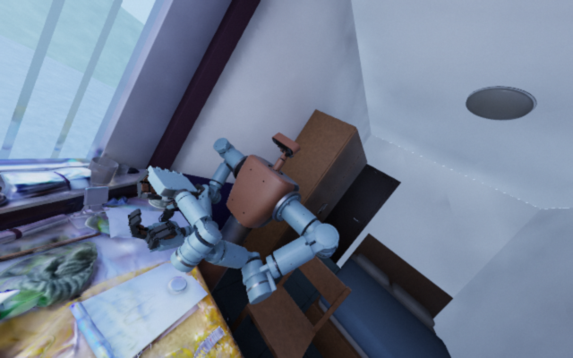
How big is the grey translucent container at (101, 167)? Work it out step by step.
True size ~ 12.1 cm
Edges: (95, 184), (106, 158)
Size in the image = sqrt((106 - 95)**2 + (184 - 158)**2) = 28 px
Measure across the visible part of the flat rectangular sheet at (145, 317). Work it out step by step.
True size ~ 21.7 cm
Edges: (129, 280), (156, 342)
Size in the image = sqrt((156 - 129)**2 + (342 - 280)**2) = 68 px
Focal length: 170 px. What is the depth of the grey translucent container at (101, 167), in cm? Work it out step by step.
Depth = focal length * true size / size in the image = 170 * 12.1 / 28 = 73.5 cm
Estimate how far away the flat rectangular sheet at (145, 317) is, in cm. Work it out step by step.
Depth = focal length * true size / size in the image = 170 * 21.7 / 68 = 54.2 cm
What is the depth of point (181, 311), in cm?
57.0
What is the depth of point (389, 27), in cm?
136.8
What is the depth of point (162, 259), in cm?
69.6
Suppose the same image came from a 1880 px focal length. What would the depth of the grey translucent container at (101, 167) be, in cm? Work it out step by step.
Depth = focal length * true size / size in the image = 1880 * 12.1 / 28 = 812.4 cm
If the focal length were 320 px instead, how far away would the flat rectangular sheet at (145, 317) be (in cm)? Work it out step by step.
Depth = focal length * true size / size in the image = 320 * 21.7 / 68 = 102.1 cm
